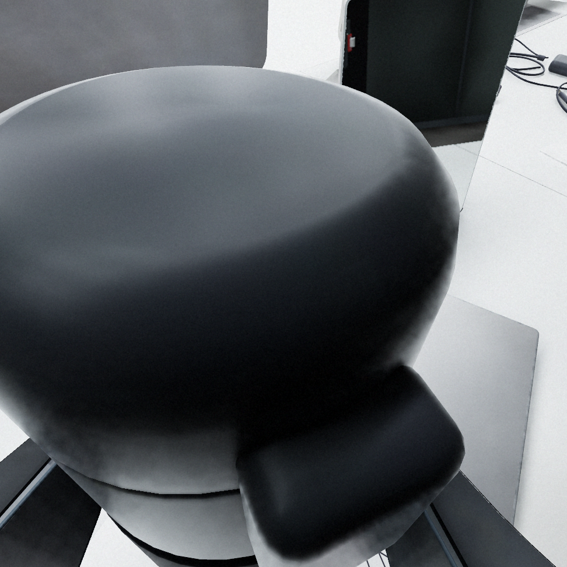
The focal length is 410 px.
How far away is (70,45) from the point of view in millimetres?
483

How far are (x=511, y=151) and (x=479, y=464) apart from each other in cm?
51.5

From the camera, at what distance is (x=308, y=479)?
0.113ft

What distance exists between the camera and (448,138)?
1.394 feet

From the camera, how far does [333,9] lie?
41.78 inches

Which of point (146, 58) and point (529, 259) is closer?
point (529, 259)

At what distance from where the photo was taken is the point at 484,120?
0.43m

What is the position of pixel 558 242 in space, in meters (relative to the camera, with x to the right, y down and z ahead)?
(0.326, -0.048, 0.484)

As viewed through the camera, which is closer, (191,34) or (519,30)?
(191,34)

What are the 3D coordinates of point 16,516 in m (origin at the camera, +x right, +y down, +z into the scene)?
(-0.044, 0.039, 0.068)

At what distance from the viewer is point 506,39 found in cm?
38.6

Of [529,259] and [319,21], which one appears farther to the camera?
[319,21]

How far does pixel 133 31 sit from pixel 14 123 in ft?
1.91

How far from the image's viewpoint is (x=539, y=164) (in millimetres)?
601

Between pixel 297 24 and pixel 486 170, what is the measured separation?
0.63 metres

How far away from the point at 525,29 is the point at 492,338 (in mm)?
1057

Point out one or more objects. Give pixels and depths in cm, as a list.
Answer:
- black cylinder (231,419): 3.3 cm
- coiled cable (560,93): 75.3 cm

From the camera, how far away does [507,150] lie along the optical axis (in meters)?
0.62
